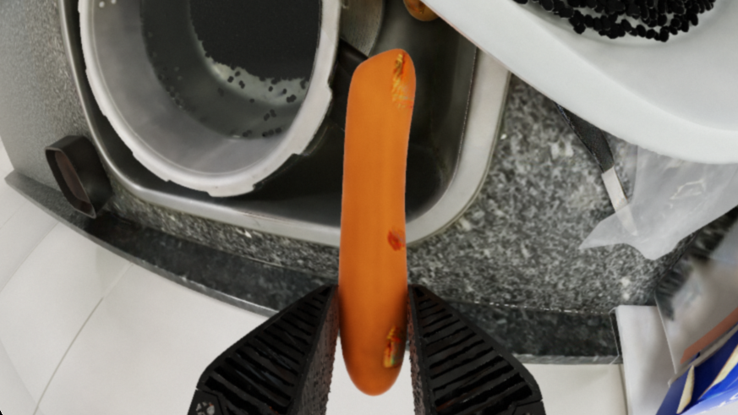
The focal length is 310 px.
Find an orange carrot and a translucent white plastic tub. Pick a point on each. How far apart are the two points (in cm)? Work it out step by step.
Orange carrot: at (381, 209), depth ≈ 9.9 cm
Translucent white plastic tub: at (709, 276), depth ≈ 15.2 cm
Offset in the image plane ≈ 27.0 cm
Depth offset = 15.2 − 9.9 = 5.3 cm
Straight-line distance = √(offset in the image plane² + depth offset²) = √(27.0² + 5.3²) = 27.5 cm
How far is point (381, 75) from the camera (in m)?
0.114
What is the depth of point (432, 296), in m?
0.089
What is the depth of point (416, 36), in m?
0.295
